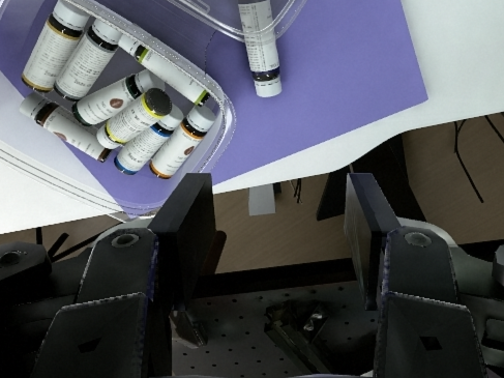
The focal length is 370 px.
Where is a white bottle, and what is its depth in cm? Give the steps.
Location: (259, 62)
Endpoints: (249, 65), (279, 61)
Span in the image = √((279 - 249)² + (65 - 61)²) = 30 px
Actual span ≈ 2.4 cm
Distance from the camera = focal length × actual span / span in the image = 370 × 2.4 / 30 = 29.6 cm
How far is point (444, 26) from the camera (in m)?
0.294
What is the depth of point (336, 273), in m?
0.404
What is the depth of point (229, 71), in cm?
31.3
